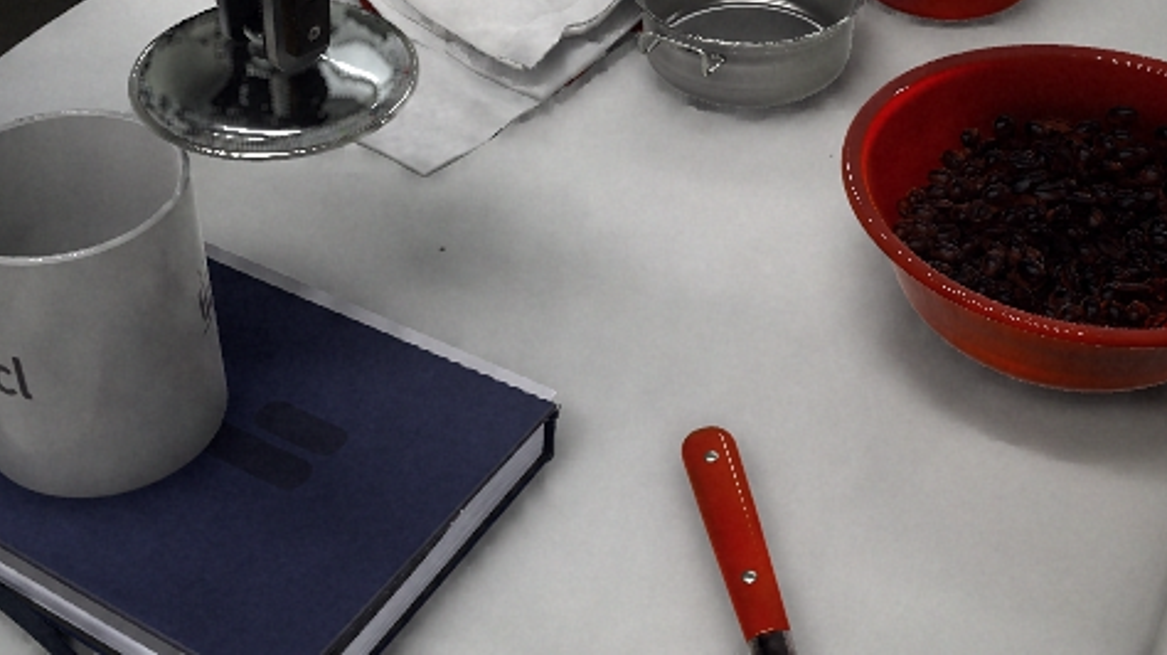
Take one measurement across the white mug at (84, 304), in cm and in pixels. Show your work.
Physical size ~ 12.3 cm
Edge pixels: (37, 114), (130, 489)
Size in pixels = sqrt((130 - 37)**2 + (489 - 114)**2) = 386 px
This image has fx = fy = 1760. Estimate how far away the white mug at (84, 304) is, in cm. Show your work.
Distance from the camera = focal length * physical size / size in pixels = 1760 * 12.3 / 386 = 56.1 cm
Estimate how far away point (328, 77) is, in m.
0.553
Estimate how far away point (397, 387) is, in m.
0.591
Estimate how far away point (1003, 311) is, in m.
0.550
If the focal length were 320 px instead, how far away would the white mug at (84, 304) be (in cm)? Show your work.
Distance from the camera = focal length * physical size / size in pixels = 320 * 12.3 / 386 = 10.2 cm
